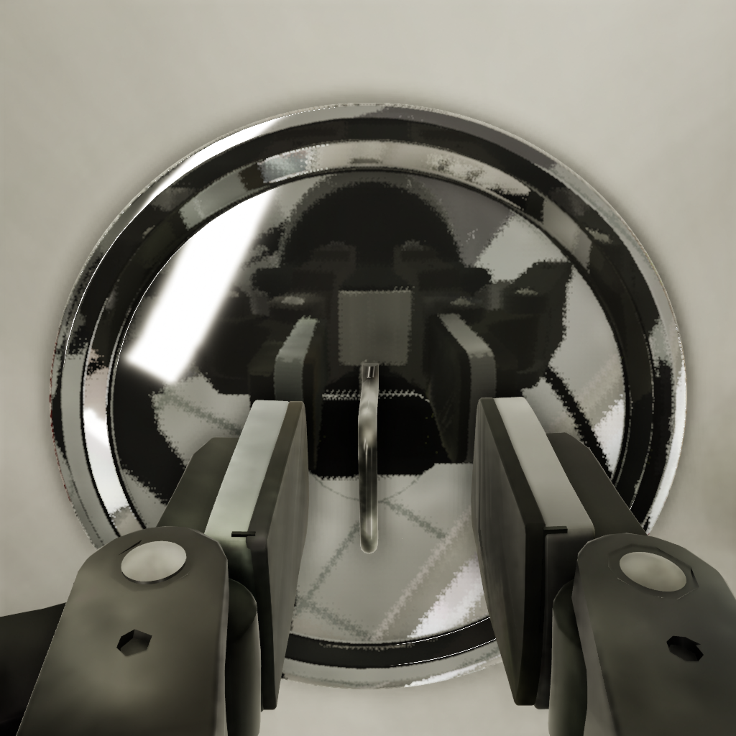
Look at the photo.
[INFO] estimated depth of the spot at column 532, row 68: 3.6 inches
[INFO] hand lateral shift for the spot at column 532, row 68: right: 0.8 inches
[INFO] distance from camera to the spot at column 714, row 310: 4.1 inches
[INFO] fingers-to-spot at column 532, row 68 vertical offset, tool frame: up: 2.1 inches
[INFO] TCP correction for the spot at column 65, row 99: left: 1.8 inches, up: 1.9 inches
